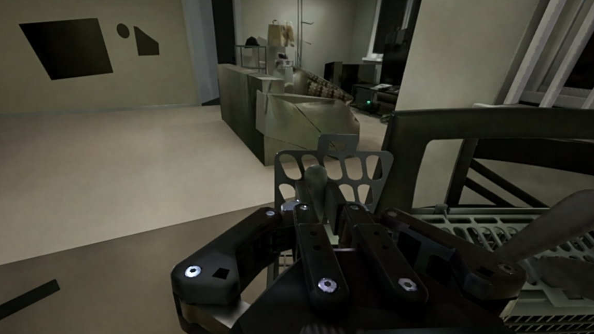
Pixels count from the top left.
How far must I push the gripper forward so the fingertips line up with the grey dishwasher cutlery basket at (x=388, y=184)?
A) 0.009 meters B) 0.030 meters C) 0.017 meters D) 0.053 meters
B
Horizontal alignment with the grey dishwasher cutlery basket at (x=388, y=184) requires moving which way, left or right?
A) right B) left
A
